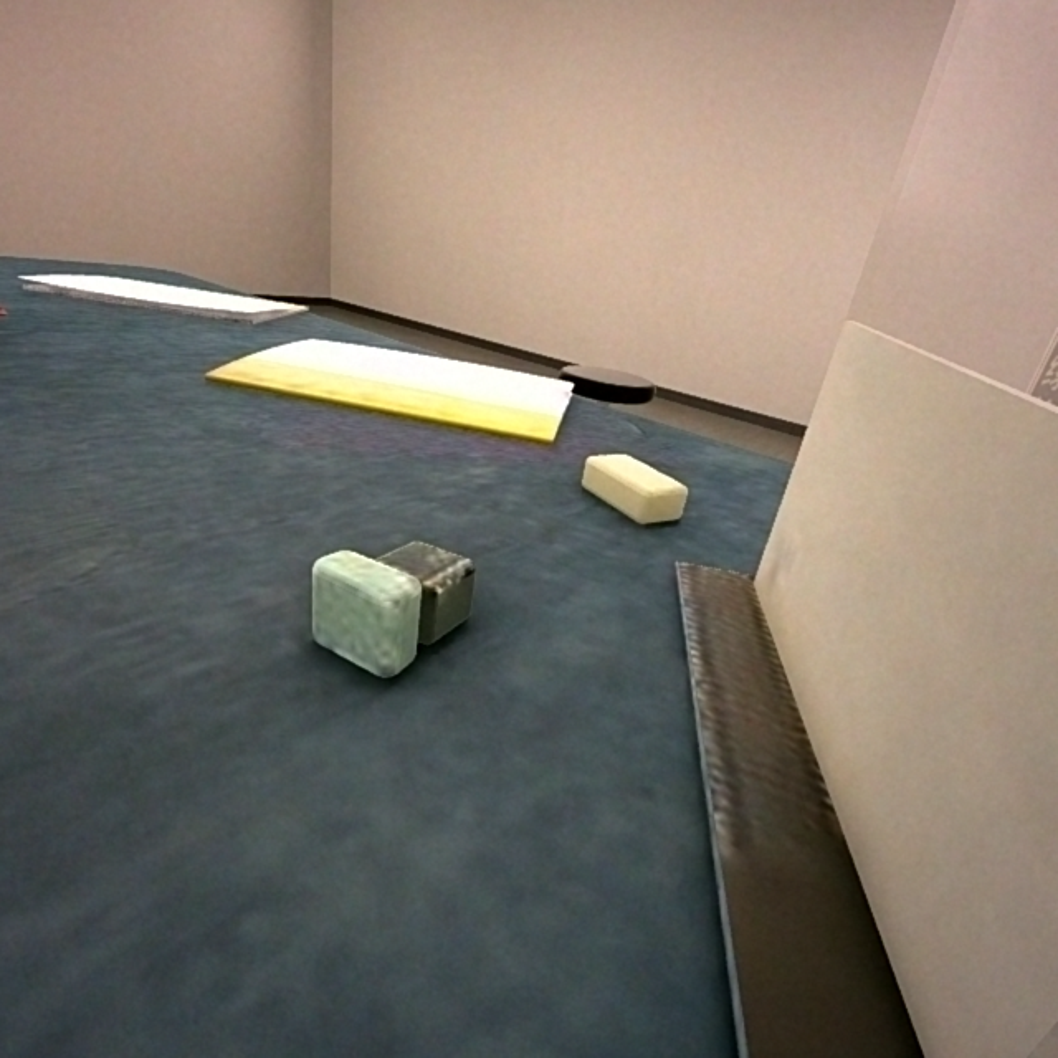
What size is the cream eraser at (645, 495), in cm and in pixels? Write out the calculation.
Physical size ~ 4.9 cm
Endpoints: (585, 463), (680, 514)
Size in pixels = sqrt((680 - 585)**2 + (514 - 463)**2) = 108 px
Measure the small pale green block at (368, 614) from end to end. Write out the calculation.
Physical size ~ 2.7 cm
Endpoints: (312, 592), (418, 634)
Size in pixels = sqrt((418 - 312)**2 + (634 - 592)**2) = 114 px
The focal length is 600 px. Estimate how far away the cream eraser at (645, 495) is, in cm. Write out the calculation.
Depth = focal length * physical size / size in pixels = 600 * 4.9 / 108 = 27.2 cm
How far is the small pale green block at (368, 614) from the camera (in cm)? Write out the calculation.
Depth = focal length * physical size / size in pixels = 600 * 2.7 / 114 = 14.2 cm
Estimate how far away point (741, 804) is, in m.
0.121
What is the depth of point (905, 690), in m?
0.107
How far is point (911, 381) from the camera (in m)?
0.128
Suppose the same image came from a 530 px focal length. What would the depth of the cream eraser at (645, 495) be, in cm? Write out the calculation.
Depth = focal length * physical size / size in pixels = 530 * 4.9 / 108 = 24.0 cm
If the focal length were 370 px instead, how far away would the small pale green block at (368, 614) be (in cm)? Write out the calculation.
Depth = focal length * physical size / size in pixels = 370 * 2.7 / 114 = 8.8 cm
